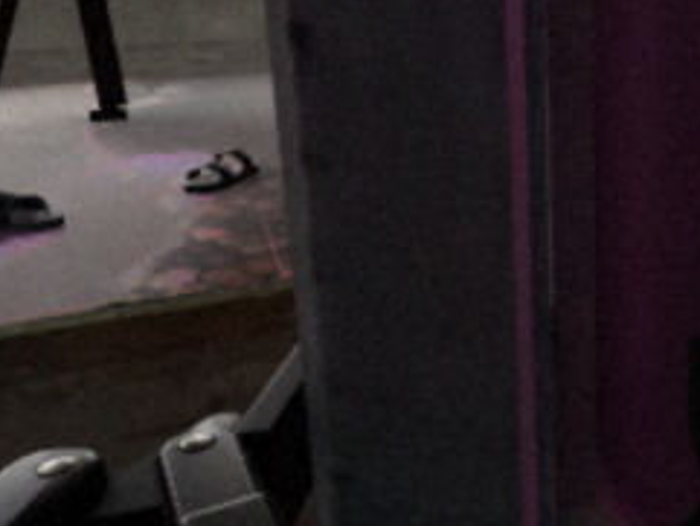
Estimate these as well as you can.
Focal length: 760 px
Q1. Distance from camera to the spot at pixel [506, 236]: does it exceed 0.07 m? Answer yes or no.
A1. Yes.

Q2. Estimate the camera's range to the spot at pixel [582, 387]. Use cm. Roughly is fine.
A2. It's about 99 cm away.

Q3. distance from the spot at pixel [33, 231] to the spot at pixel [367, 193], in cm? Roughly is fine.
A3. Around 136 cm, point to point.

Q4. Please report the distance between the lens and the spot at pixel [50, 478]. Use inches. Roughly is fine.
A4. 5 in.

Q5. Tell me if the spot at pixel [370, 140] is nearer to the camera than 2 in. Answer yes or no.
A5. No.

